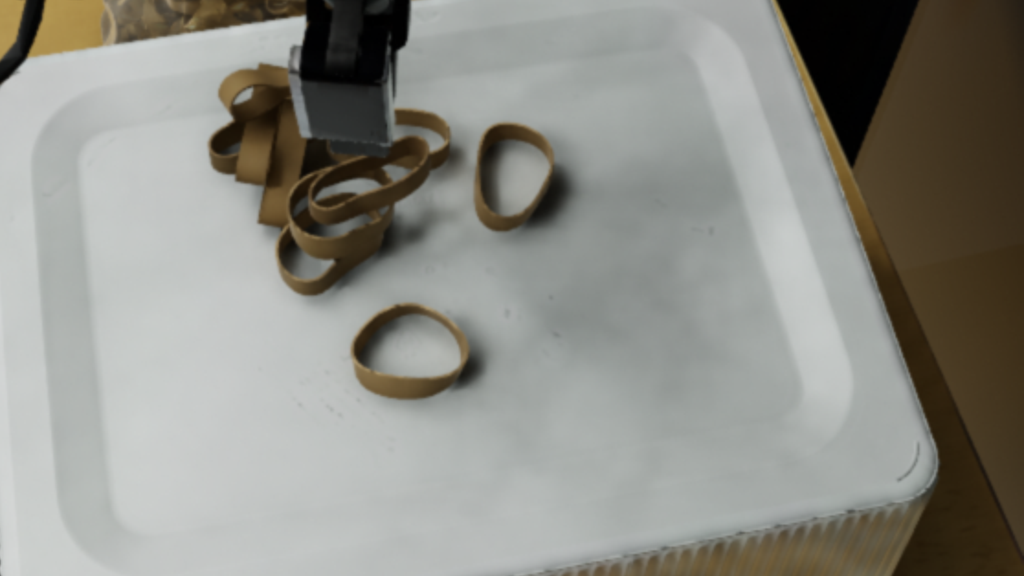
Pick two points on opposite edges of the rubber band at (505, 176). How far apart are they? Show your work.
Real span ≈ 3.2 cm
Opposite edges: (475, 173), (550, 182)
Span in pixels = √((550 - 475)² + (182 - 173)²) = 76 px
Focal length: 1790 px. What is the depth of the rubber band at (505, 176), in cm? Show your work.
Depth = focal length × real span / span in pixels = 1790 × 3.2 / 76 = 75.4 cm
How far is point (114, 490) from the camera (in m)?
0.682
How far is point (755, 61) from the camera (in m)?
0.789
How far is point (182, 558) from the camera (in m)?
0.663
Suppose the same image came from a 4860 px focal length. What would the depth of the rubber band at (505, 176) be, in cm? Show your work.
Depth = focal length × real span / span in pixels = 4860 × 3.2 / 76 = 204.6 cm
